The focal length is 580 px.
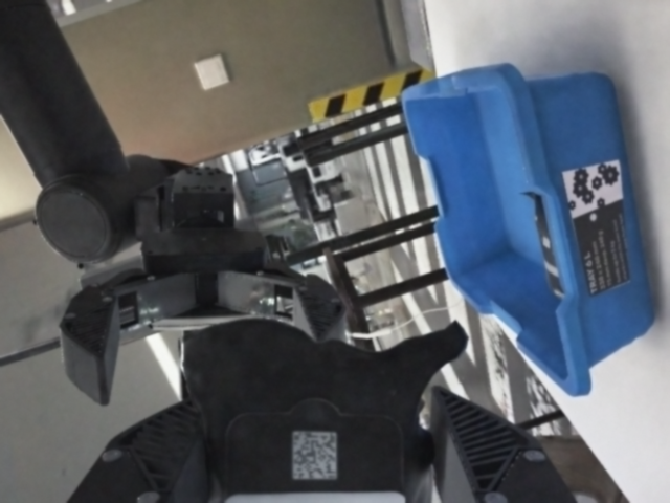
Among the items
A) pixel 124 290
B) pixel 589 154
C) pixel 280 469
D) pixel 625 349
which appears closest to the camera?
pixel 280 469

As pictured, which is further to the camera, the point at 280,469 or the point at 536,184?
the point at 536,184

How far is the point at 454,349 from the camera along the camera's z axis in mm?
170

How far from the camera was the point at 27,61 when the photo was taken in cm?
43.8

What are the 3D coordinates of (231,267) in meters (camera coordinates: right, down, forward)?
(-0.065, 0.010, 0.365)

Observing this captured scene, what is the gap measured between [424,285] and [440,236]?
861 mm

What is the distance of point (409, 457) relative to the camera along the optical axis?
17.3cm

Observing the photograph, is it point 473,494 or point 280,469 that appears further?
point 280,469

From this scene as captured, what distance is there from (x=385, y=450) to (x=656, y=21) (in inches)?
11.57

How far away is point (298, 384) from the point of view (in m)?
0.169

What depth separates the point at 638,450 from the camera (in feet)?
1.713

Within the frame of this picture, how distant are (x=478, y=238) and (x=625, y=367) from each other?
23.0 cm

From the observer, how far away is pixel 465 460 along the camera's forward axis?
152mm

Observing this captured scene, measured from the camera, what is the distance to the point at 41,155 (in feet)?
1.481

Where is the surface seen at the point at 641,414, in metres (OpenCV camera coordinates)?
(0.262, 0.140, 0.494)

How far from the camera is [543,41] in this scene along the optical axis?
45.4 cm

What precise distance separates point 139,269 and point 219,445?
9.07 inches
